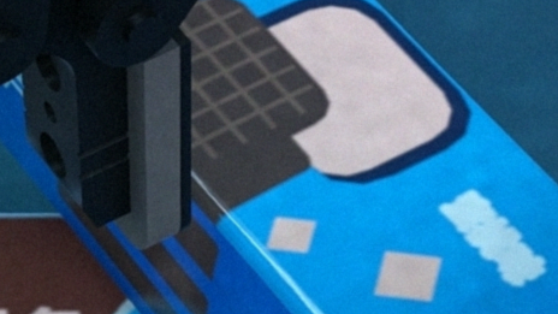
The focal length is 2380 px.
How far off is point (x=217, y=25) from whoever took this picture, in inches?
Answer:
15.4 in
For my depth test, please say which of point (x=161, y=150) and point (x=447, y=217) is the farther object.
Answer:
point (x=447, y=217)
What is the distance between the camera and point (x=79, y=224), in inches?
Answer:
16.3 in
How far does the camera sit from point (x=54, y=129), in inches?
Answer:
11.6 in
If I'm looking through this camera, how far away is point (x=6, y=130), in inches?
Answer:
16.8 in
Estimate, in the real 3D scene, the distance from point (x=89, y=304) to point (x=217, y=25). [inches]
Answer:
2.1 in
